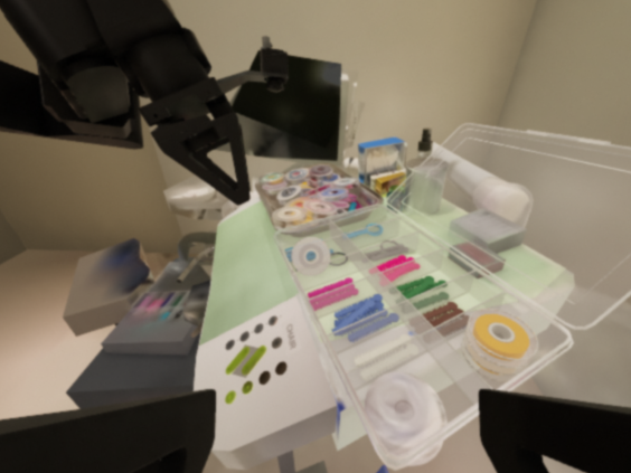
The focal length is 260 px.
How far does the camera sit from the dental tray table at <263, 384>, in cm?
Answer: 25.4 centimetres
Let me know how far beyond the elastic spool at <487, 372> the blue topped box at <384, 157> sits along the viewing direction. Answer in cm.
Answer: 32.0 centimetres
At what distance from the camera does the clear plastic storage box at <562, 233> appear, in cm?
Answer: 24.4 centimetres
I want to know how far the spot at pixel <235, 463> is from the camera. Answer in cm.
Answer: 24.2 centimetres
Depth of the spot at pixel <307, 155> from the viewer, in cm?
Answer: 93.5 centimetres
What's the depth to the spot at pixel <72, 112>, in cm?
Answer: 33.4 centimetres
